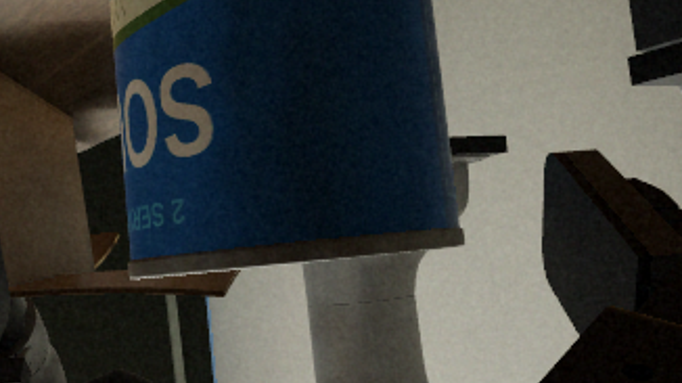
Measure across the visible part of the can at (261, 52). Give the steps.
Real span ~ 6.0 cm
Edge pixels: (115, 63), (436, 39)
Span in pixels = sqrt((436 - 115)**2 + (63 - 39)**2) = 322 px
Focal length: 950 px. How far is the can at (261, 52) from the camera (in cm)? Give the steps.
Depth = focal length * real span / span in pixels = 950 * 6.0 / 322 = 17.7 cm
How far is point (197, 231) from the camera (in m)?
0.162
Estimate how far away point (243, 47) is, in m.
0.161
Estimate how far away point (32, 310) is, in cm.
87.1
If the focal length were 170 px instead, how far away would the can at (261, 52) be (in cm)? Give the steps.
Depth = focal length * real span / span in pixels = 170 * 6.0 / 322 = 3.2 cm
